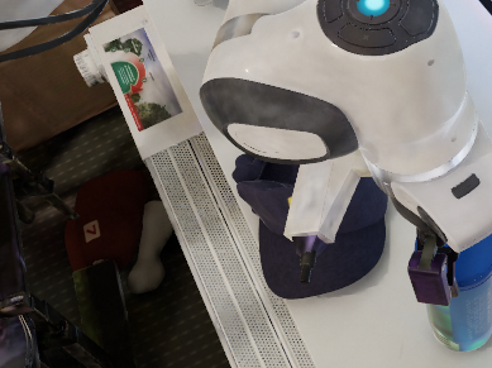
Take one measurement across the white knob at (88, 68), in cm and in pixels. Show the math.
True size ≈ 6.0 cm
Endpoints: (80, 53), (98, 84)
Size in the image = √((98 − 80)² + (84 − 53)²) = 36 px
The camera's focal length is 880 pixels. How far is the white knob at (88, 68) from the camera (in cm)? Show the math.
Distance from the camera = focal length × true size / size in the image = 880 × 6.0 / 36 = 146.7 cm
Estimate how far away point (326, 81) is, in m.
0.535
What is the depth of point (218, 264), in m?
1.273
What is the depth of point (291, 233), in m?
0.666
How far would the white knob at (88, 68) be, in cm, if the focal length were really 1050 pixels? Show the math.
Distance from the camera = focal length × true size / size in the image = 1050 × 6.0 / 36 = 175.0 cm
